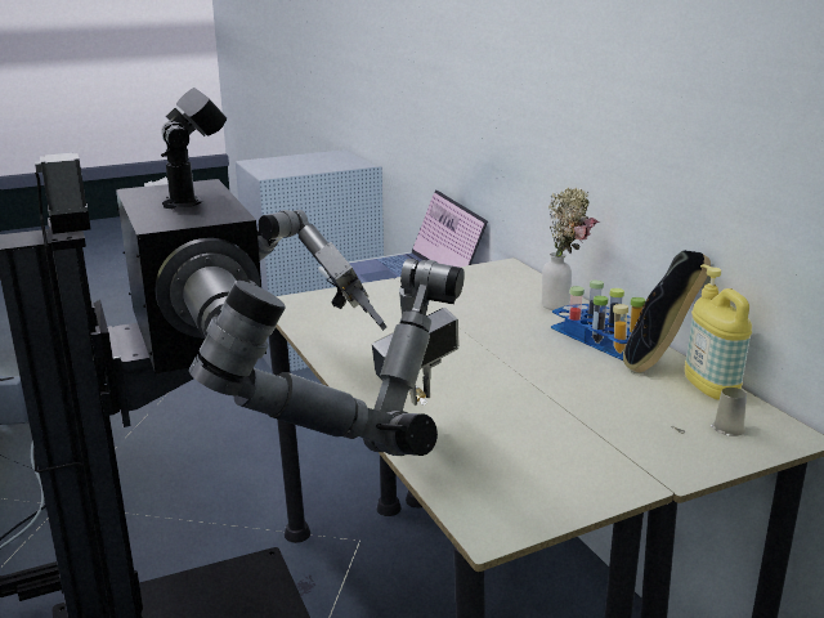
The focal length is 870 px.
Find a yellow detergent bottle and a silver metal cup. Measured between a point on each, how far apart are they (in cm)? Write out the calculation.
Yellow detergent bottle: pixel (726, 350), depth ≈ 175.4 cm
Silver metal cup: pixel (733, 422), depth ≈ 166.8 cm
Gap across the image ≈ 13.5 cm
Depth gap = 175.4 - 166.8 = 8.6 cm
Total distance = √(gap across the image² + depth gap²) = √(13.5² + 8.6²) = 16.0 cm
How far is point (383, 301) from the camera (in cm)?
232.8
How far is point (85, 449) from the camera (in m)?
1.475
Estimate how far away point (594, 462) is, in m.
1.593
